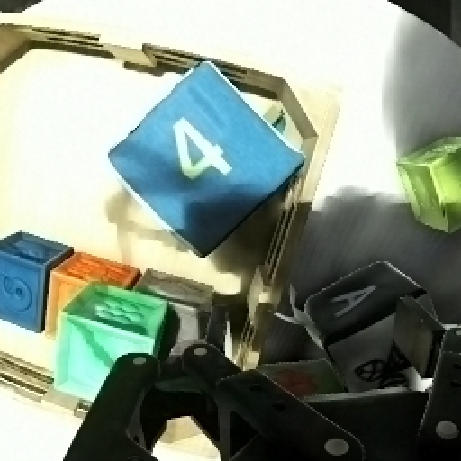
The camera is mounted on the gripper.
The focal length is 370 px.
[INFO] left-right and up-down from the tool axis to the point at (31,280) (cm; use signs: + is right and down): [-18.0, 1.2]
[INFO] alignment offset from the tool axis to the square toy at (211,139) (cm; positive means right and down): [-4.8, -7.7]
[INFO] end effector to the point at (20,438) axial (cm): 10.7
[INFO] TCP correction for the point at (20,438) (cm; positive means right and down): [-28.3, 23.0]
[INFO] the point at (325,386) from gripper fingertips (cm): 12.3
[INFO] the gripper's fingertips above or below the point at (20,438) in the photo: above
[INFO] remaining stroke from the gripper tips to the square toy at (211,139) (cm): 3.7
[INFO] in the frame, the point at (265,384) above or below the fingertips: below
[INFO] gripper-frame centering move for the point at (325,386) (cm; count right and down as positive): [3.1, 9.7]
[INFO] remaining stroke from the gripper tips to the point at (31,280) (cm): 6.2
